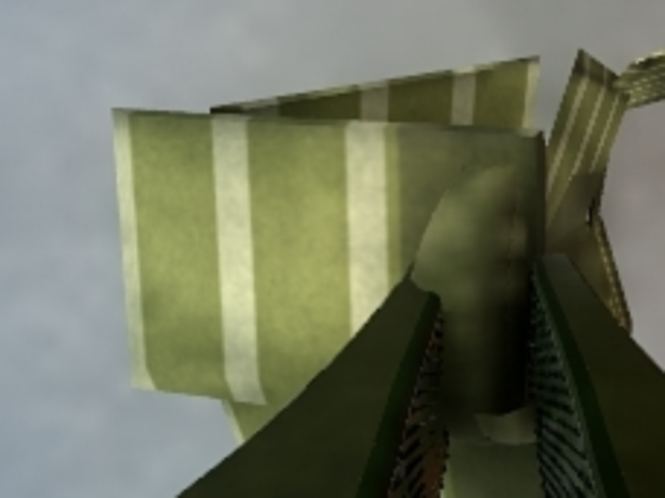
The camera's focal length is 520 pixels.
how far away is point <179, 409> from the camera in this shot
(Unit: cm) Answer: ~23.4 centimeters
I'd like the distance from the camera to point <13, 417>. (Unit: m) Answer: ~0.218 meters
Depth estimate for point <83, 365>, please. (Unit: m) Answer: ~0.221 meters
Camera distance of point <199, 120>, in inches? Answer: ~4.2 inches
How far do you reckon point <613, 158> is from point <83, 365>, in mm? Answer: ~283 millimeters
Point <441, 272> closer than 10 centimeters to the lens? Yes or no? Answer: yes
